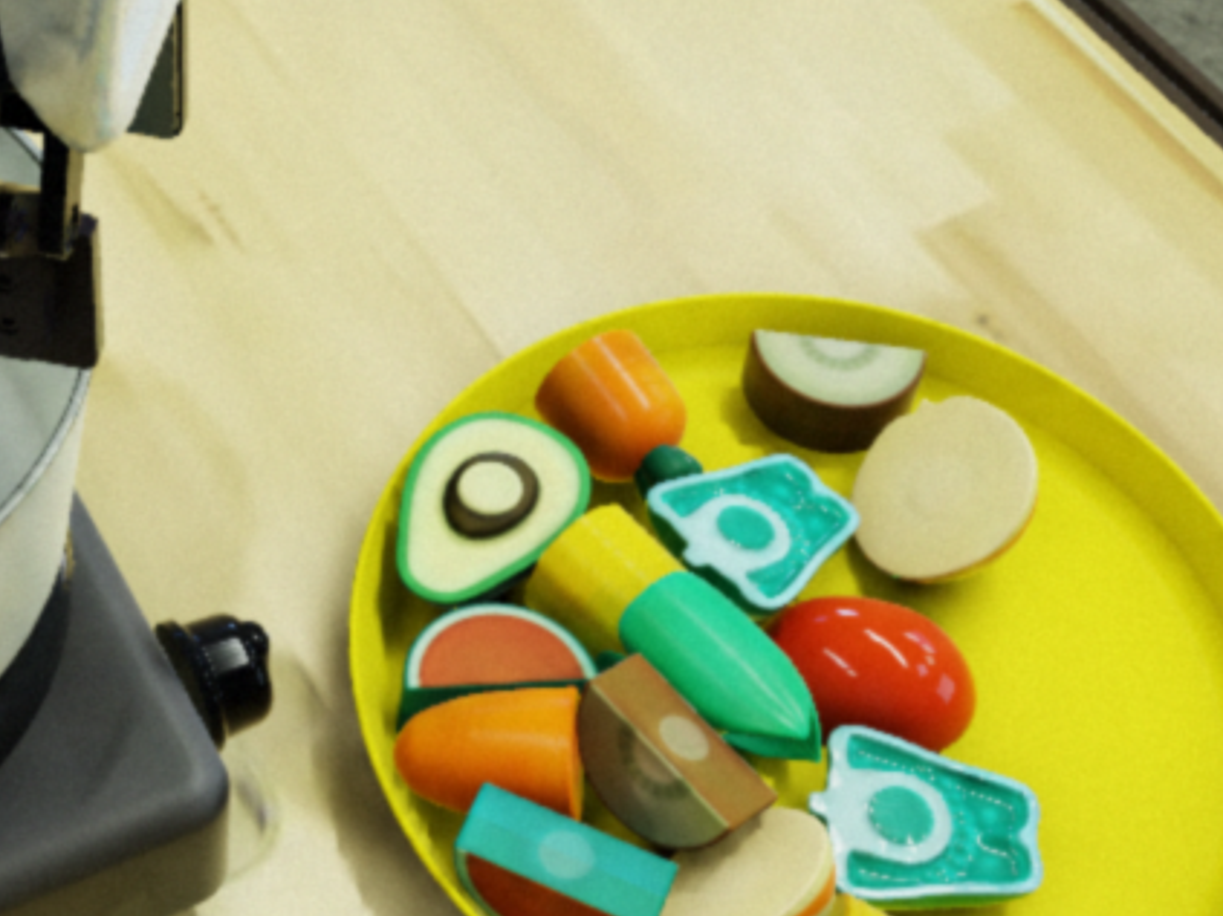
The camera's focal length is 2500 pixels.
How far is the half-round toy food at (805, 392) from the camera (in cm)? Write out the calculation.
Physical span ≈ 4.9 cm
Opposite edges: (740, 385), (913, 406)
Apparent span = √((913 - 740)² + (406 - 385)²) = 174 px
Depth = focal length × physical span / apparent span = 2500 × 4.9 / 174 = 70.4 cm
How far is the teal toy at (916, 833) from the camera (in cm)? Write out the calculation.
Physical span ≈ 5.9 cm
Opposite edges: (809, 796), (1043, 877)
Apparent span = √((1043 - 809)² + (877 - 796)²) = 248 px
Depth = focal length × physical span / apparent span = 2500 × 5.9 / 248 = 59.5 cm
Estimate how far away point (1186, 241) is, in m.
0.79
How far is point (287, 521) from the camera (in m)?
0.71
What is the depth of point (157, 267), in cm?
77.2
